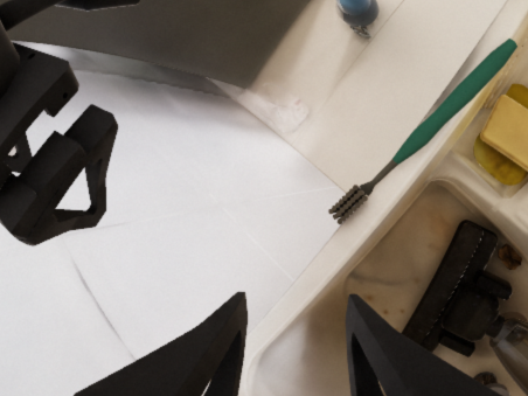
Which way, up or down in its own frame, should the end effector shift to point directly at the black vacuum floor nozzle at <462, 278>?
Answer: down
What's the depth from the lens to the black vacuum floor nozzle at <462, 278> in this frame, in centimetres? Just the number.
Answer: 40.7
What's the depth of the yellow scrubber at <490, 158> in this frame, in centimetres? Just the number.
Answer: 25.3
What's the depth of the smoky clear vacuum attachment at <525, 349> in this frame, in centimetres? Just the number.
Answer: 32.1
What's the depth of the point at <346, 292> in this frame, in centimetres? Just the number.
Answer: 51.1
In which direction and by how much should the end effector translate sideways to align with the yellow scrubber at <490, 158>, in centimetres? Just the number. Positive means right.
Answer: +18.6
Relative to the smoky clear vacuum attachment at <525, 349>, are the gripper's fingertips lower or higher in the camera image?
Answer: higher
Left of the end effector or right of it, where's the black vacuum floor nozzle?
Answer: right
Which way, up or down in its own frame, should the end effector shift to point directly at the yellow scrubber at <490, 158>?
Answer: up
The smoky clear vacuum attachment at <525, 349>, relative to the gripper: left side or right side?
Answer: right
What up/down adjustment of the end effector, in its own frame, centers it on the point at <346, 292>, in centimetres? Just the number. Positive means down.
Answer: +25.8
